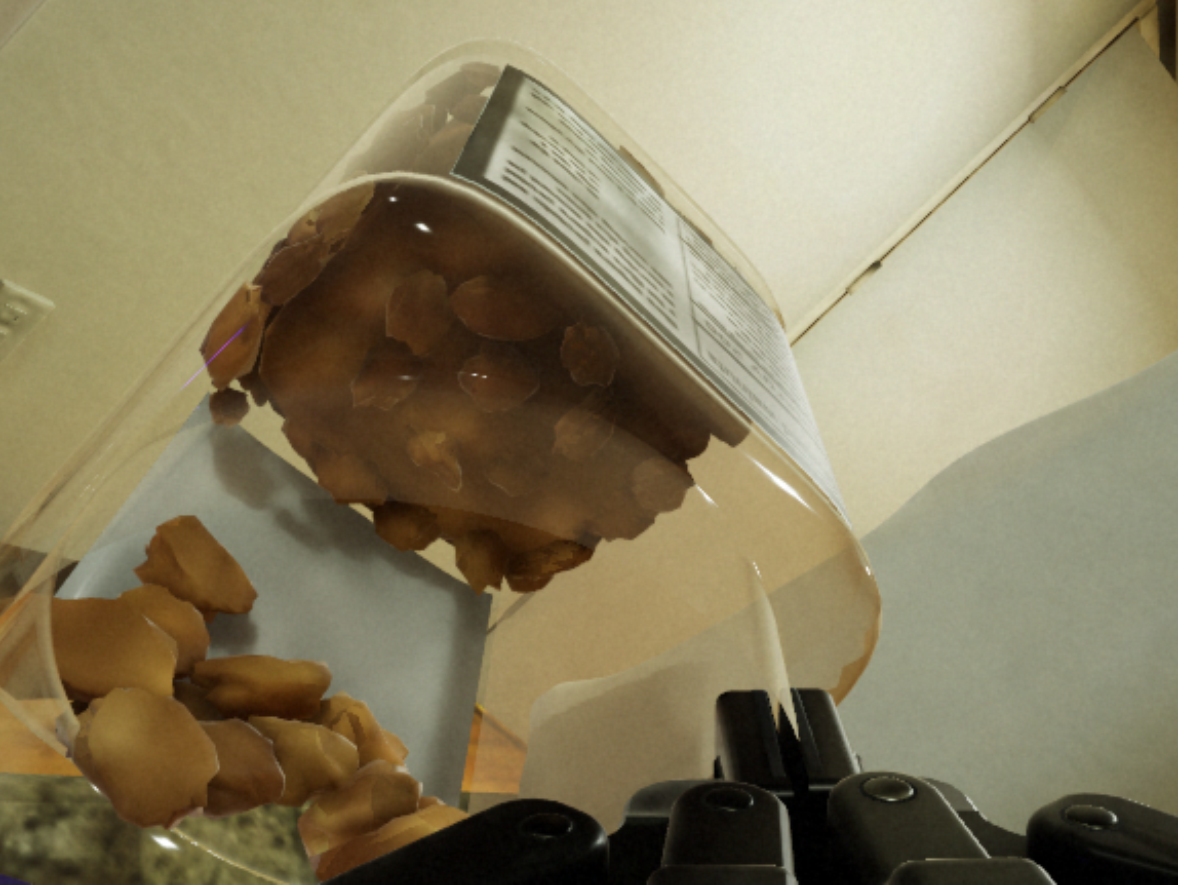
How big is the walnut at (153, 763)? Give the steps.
True size ~ 2.4 cm
Endpoints: (98, 698), (198, 816)
Size in pixels = sqrt((198 - 98)**2 + (816 - 698)**2) = 155 px
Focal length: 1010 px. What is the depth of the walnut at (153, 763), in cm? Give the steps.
Distance = focal length * true size / size in pixels = 1010 * 2.4 / 155 = 15.6 cm
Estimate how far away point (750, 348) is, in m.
0.195
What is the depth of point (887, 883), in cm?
8.2
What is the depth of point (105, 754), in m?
0.149
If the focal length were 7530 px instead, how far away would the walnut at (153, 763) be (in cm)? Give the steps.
Distance = focal length * true size / size in pixels = 7530 * 2.4 / 155 = 116.6 cm
